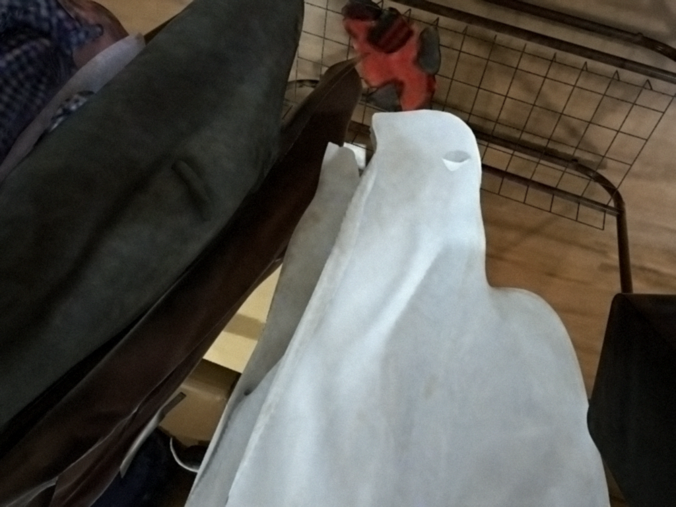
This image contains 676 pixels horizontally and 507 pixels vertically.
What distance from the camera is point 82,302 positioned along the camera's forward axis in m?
0.342

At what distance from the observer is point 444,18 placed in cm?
121.1

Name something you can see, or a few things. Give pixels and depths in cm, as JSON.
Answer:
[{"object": "clothes rack", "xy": [513, 146], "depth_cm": 131.0}]

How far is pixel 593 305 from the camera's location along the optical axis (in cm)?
156.0

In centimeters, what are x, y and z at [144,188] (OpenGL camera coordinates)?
(-13.3, 4.5, -38.8)

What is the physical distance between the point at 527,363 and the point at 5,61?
0.609 meters

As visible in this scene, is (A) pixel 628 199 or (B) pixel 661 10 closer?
(B) pixel 661 10

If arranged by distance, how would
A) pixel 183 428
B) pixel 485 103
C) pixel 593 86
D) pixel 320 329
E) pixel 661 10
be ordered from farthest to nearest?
pixel 183 428
pixel 485 103
pixel 593 86
pixel 661 10
pixel 320 329

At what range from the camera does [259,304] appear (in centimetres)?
130.5

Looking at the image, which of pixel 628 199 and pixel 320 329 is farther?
pixel 628 199

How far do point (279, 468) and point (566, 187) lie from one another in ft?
3.971

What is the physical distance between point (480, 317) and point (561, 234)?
35.39 inches

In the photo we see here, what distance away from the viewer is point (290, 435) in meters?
0.359

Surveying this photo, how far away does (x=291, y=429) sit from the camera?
361 mm

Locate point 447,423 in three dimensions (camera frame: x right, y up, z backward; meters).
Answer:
(0.108, -0.167, -0.556)

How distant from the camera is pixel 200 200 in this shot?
1.354 feet

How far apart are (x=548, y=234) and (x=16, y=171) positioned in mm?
1338

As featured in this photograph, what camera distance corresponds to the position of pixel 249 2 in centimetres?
56.5
